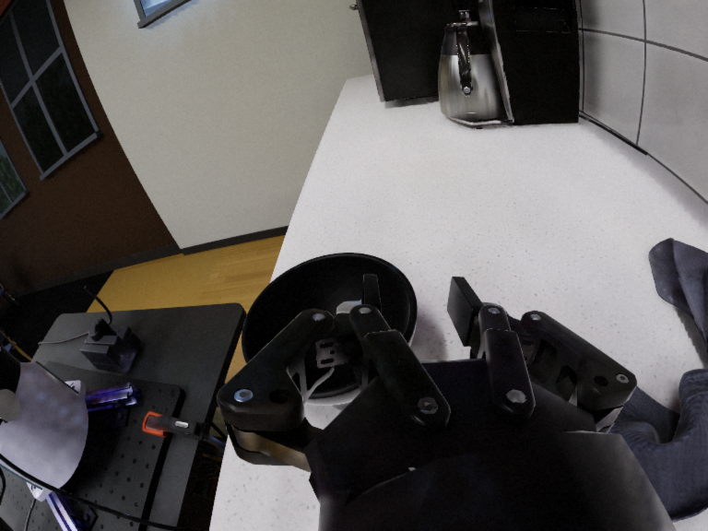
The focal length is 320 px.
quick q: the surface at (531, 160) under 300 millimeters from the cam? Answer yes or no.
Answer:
no
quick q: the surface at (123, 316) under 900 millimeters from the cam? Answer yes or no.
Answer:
yes
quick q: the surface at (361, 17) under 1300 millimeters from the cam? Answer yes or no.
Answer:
yes
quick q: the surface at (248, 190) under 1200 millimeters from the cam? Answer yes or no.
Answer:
no
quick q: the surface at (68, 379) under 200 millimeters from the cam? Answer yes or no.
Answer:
no
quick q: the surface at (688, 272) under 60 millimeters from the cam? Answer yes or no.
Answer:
no
